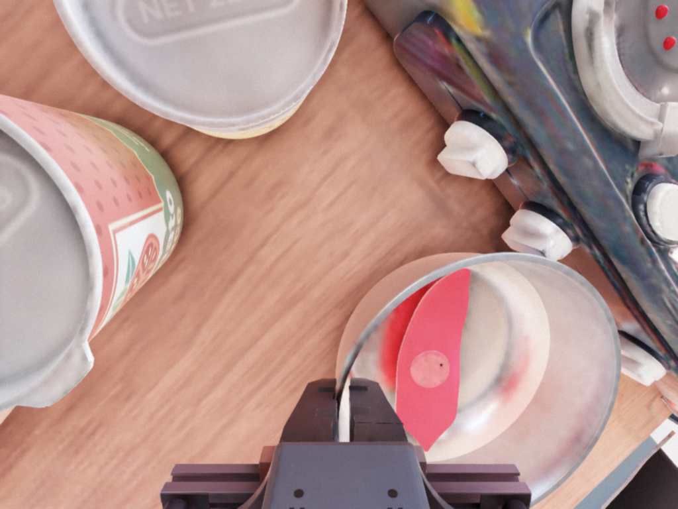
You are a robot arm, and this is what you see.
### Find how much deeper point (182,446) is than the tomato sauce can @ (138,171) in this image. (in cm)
Estimated 6.8 cm.

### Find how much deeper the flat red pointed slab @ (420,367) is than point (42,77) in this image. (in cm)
Estimated 3.9 cm.

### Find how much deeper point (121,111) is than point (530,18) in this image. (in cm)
Estimated 2.4 cm.

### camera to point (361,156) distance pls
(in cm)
Looks like 15.7 cm.

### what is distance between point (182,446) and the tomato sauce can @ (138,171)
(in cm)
They're about 13.3 cm apart.

